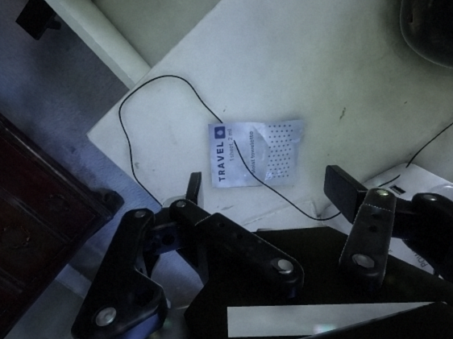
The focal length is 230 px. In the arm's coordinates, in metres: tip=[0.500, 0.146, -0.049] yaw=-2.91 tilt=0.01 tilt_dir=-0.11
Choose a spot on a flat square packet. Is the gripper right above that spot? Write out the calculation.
Flat square packet: at (263, 152)
Spot straight below the gripper: (255, 158)
Gap right in the picture ≈ 0.006 m
Gap up in the picture ≈ 0.006 m
Picture right, in the arm's axes = (cos(yaw), sin(yaw)) = (cos(-2.91), sin(-2.91)) = (-0.973, -0.230)
Picture up, in the arm's axes = (-sin(yaw), cos(yaw)) = (0.230, -0.973)
Move = gap right · picture right + gap up · picture up = 0.006 · (-0.973, -0.230) + 0.006 · (0.230, -0.973) = (-0.004, -0.007) m
Goal = tip + move = (0.500, 0.146) + (-0.004, -0.007) = (0.496, 0.139) m
Length of the move = √((-0.004)² + (-0.007)²) = 0.008 m
Lined up (within 0.02 m)? 0.008 < 0.02, so yes
